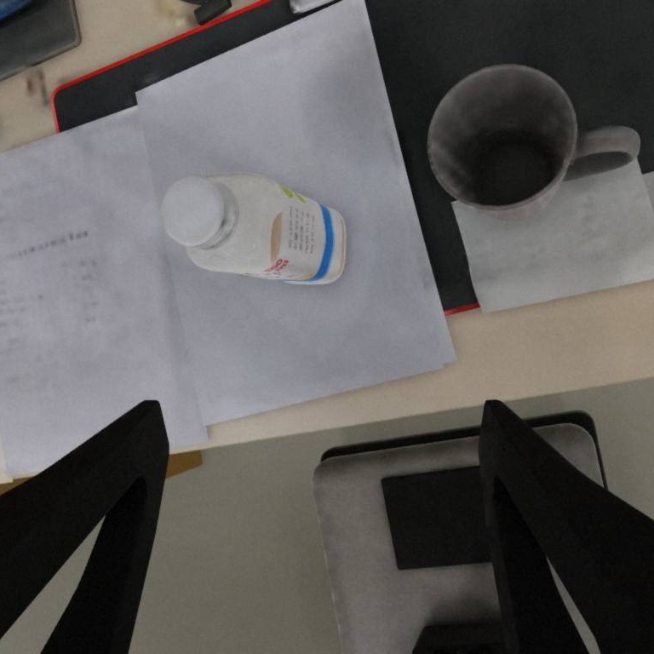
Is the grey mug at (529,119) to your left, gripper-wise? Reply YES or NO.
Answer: NO.
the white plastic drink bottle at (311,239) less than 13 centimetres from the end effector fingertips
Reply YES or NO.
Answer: NO.
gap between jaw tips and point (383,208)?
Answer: 38.1 centimetres.
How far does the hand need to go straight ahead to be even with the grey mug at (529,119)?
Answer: 33.3 centimetres.
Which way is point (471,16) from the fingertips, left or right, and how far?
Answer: Right by 9.1 centimetres.
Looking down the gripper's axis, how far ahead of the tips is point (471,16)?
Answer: 42.4 centimetres.
